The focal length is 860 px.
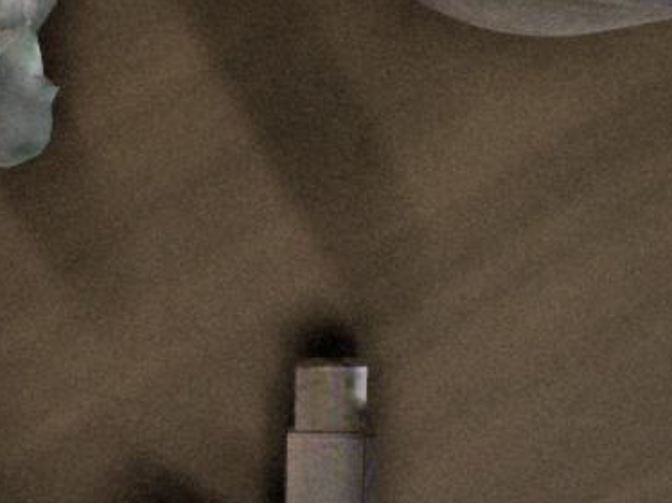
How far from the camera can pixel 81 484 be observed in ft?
0.481

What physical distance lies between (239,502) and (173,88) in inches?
2.82

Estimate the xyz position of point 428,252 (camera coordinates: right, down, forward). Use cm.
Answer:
(1.5, 0.0, 14.3)

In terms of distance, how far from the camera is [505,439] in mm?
150

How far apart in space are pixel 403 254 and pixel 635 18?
0.054 m

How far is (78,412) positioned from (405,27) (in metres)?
0.084

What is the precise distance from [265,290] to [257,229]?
0.010m

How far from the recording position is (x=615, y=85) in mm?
140

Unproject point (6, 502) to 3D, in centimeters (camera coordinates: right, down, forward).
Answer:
(-5.8, 4.4, 14.6)

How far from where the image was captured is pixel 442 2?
126 millimetres

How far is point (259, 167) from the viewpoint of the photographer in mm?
138

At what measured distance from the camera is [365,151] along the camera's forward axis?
13.9 centimetres

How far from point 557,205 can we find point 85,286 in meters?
0.079

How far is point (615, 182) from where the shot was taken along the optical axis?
0.468 ft

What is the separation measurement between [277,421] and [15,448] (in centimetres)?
4.6

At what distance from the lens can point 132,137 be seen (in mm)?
136

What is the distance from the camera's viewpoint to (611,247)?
5.69 inches

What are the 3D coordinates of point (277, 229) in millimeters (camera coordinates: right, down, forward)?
(-10, -4, 140)
